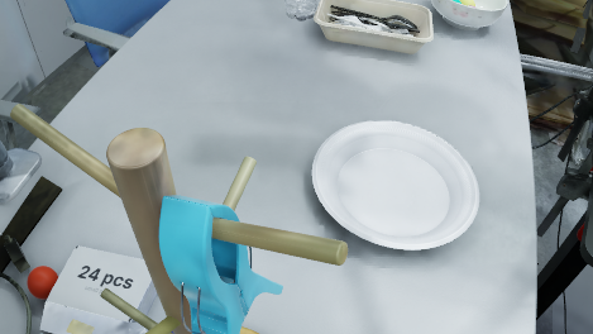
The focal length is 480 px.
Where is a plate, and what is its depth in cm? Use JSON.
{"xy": [422, 200], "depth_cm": 60.5}
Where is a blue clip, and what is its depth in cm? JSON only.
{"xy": [223, 265], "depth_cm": 24.0}
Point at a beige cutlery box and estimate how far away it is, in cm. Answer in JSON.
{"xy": [331, 29], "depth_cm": 80.7}
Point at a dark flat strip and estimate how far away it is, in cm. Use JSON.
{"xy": [46, 191], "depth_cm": 63.6}
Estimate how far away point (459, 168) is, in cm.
61.0
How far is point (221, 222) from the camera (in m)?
0.19
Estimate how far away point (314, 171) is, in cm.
60.7
